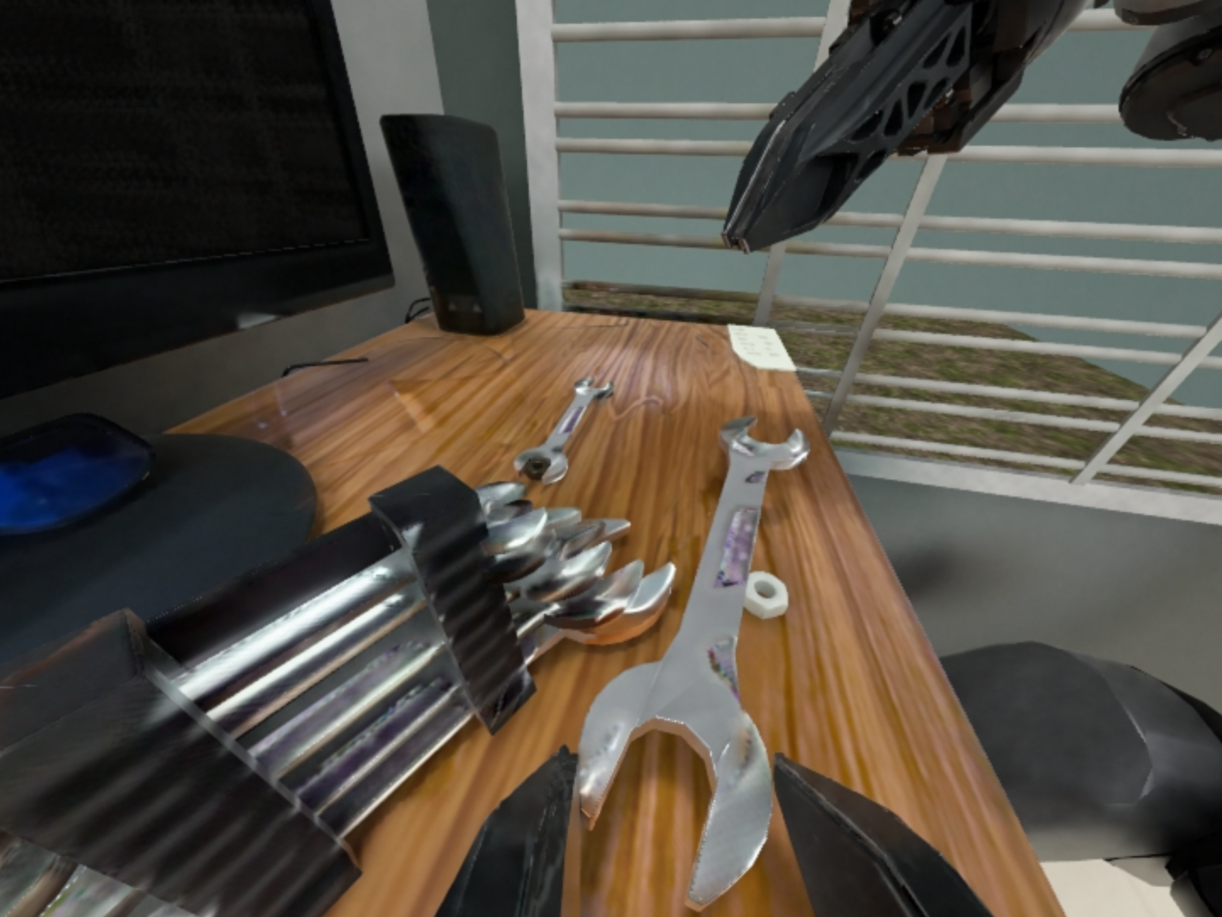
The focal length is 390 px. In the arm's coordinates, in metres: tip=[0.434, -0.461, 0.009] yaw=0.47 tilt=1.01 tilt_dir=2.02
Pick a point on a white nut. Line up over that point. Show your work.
White nut: at (777, 590)
Where the gripper would land: (653, 819)
Error right in the image ≈ 0.050 m
Error up in the image ≈ 0.061 m
Image right, in the arm's axes = (cos(yaw), sin(yaw)) = (cos(0.47), sin(0.47)) = (0.892, 0.453)
Image up, in the arm's axes = (-sin(yaw), cos(yaw)) = (-0.453, 0.892)
Move = error right * image right + error up * image up = 0.050 * (0.892, 0.453) + 0.061 * (-0.453, 0.892) = (0.017, 0.077) m
Goal = tip + move = (0.434, -0.461) + (0.017, 0.077) = (0.451, -0.384) m
Distance to move = sqrt(0.017^2 + 0.077^2) = 0.079 m
Lined up before moving (within 0.02 m)? 0.079 >= 0.02, so no
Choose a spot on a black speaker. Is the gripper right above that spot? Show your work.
Black speaker: at (448, 156)
Where the gripper would land: (653, 819)
Error right in the image ≈ -0.137 m
Error up in the image ≈ 0.347 m
Image right, in the arm's axes = (cos(yaw), sin(yaw)) = (cos(0.47), sin(0.47)) = (0.892, 0.453)
Image up, in the arm's axes = (-sin(yaw), cos(yaw)) = (-0.453, 0.892)
Move = error right * image right + error up * image up = -0.137 * (0.892, 0.453) + 0.347 * (-0.453, 0.892) = (-0.279, 0.247) m
Goal = tip + move = (0.434, -0.461) + (-0.279, 0.247) = (0.155, -0.214) m
Distance to move = sqrt((-0.279)^2 + 0.247^2) = 0.373 m
Lined up (within 0.02 m)? 0.373 >= 0.02, so no
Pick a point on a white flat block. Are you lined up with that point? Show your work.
White flat block: at (749, 350)
Where the gripper would land: (653, 819)
Error right in the image ≈ 0.124 m
Error up in the image ≈ 0.336 m
Image right, in the arm's axes = (cos(yaw), sin(yaw)) = (cos(0.47), sin(0.47)) = (0.892, 0.453)
Image up, in the arm's axes = (-sin(yaw), cos(yaw)) = (-0.453, 0.892)
Move = error right * image right + error up * image up = 0.124 * (0.892, 0.453) + 0.336 * (-0.453, 0.892) = (-0.042, 0.356) m
Goal = tip + move = (0.434, -0.461) + (-0.042, 0.356) = (0.392, -0.105) m
Distance to move = sqrt((-0.042)^2 + 0.356^2) = 0.358 m
Lined up (within 0.02 m)? 0.358 >= 0.02, so no
